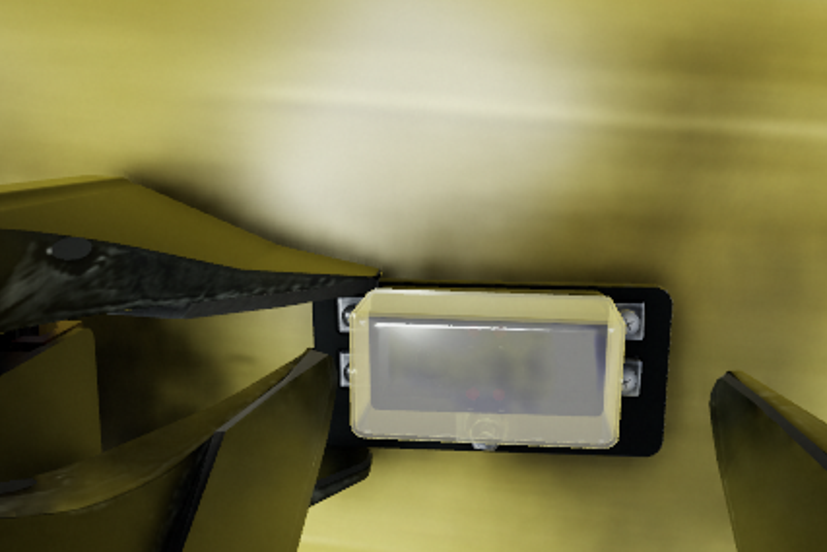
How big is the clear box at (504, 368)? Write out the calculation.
Real span ≈ 6.5 cm
Endpoints: (349, 363), (622, 373)
Apparent span = √((622 − 349)² + (373 − 363)²) = 273 px
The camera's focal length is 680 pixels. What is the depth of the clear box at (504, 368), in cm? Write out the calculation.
Depth = focal length × real span / apparent span = 680 × 6.5 / 273 = 16.2 cm
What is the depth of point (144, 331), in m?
0.203
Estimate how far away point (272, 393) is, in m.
0.115
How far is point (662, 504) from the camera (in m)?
0.204
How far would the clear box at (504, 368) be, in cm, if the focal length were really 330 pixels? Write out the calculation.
Depth = focal length × real span / apparent span = 330 × 6.5 / 273 = 7.9 cm
